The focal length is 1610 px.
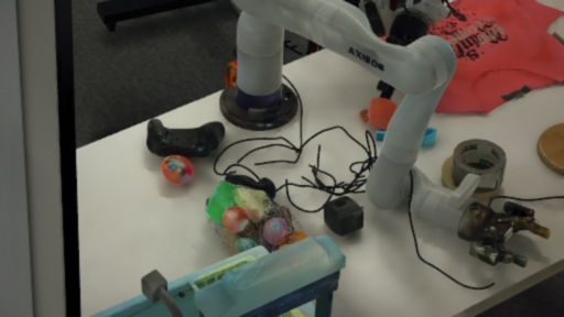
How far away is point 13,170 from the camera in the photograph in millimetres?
2154

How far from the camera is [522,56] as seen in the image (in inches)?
135.37

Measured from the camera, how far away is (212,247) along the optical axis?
299.8 cm

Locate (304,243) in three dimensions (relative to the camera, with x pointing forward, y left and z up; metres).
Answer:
(2.525, -0.035, -0.134)

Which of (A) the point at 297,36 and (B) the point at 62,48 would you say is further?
(A) the point at 297,36

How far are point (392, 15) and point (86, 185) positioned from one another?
28.63 inches

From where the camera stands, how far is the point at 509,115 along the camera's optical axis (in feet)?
10.856

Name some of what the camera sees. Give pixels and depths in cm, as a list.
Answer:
- red toy (175, 175): 309.2 cm
- gray duct tape roll (485, 155): 314.2 cm
- black power adapter (346, 215): 299.7 cm
- orange red cup (381, 112): 323.3 cm
- black game controller (162, 142): 314.5 cm

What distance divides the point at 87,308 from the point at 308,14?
669 millimetres

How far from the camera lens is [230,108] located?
327.0cm

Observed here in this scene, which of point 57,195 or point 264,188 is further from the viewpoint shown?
point 264,188

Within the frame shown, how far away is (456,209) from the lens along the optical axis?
9.722ft

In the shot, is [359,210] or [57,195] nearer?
[57,195]

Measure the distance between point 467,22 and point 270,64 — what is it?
54.5 centimetres

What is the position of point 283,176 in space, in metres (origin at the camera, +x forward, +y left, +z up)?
(3.150, -0.003, -0.035)

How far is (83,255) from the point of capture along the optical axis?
2.973 meters

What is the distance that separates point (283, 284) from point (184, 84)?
2.092 m

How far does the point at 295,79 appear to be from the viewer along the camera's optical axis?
133.04 inches
